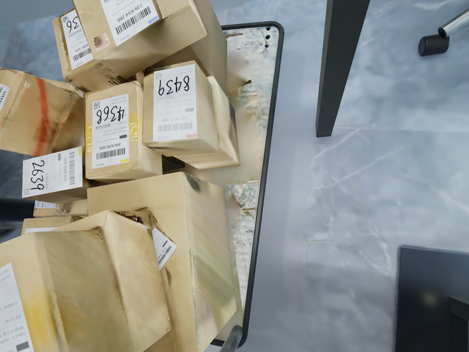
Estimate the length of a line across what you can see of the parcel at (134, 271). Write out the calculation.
Real size: about 20.1 cm
Edges: (93, 214), (170, 322)
Size in pixels = sqrt((170 - 93)^2 + (322 - 214)^2) = 133 px
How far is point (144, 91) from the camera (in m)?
0.485
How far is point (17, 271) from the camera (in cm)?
27.6
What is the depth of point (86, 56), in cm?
51.7
